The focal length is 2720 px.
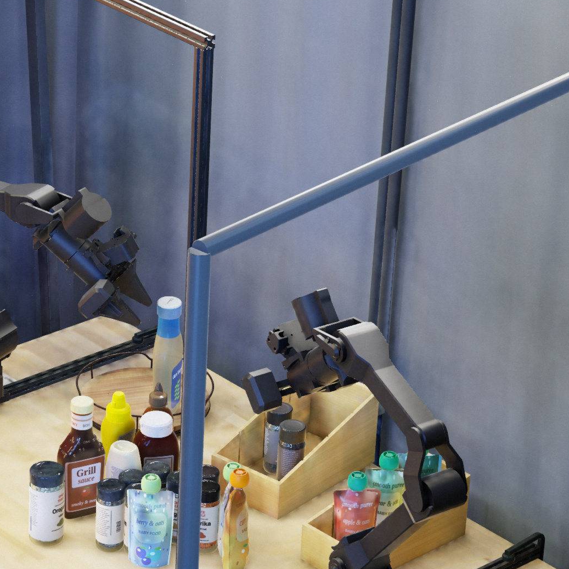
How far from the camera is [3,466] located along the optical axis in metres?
4.519

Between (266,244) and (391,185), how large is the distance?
0.406 m

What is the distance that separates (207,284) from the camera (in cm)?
274.5

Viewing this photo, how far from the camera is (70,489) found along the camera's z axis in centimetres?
434.4

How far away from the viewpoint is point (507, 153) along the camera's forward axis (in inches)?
175.27

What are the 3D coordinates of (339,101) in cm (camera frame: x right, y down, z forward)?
(9.6, -31.8, 471.1)

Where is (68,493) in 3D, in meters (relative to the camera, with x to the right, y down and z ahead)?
(-0.346, 0.335, 4.347)

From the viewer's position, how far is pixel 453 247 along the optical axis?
181.41 inches

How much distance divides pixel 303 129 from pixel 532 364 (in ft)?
2.015

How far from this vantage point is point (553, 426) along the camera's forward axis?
453.7cm

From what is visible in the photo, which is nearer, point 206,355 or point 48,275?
point 206,355

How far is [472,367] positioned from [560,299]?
0.892 feet

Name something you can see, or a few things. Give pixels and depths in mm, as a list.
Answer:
- black capped spice jar [46,533]: 4281 mm
- orange capped baby food pouch [238,509]: 4209 mm

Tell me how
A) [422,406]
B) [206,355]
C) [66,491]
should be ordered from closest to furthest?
[206,355] < [422,406] < [66,491]

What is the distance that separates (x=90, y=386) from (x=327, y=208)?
1.722ft

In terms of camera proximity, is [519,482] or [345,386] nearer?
[345,386]

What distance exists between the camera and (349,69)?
4671 mm

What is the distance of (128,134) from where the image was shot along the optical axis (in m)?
5.130
